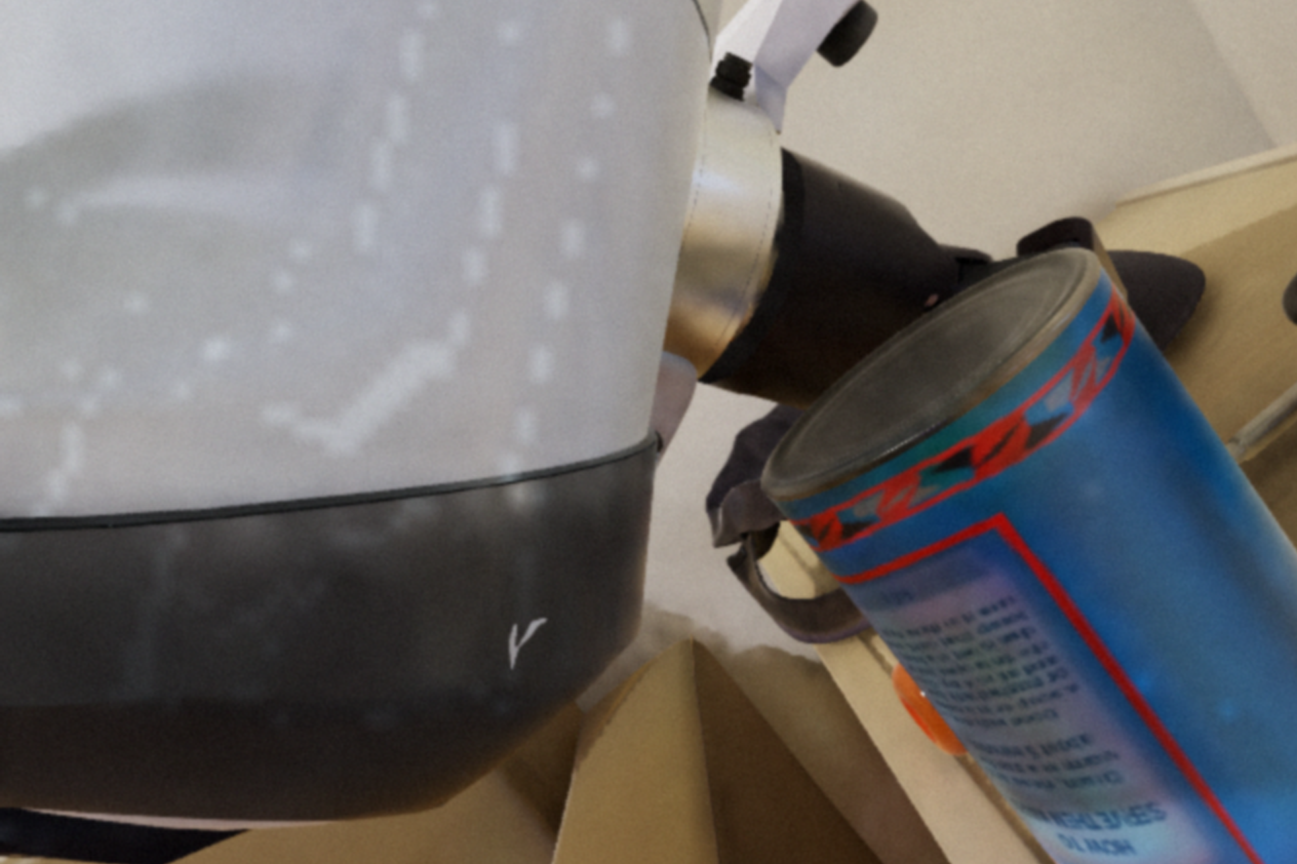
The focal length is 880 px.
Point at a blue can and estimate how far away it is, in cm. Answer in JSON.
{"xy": [1021, 521], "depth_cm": 13.4}
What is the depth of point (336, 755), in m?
0.082
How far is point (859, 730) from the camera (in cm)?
68.3
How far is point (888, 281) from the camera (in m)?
0.249
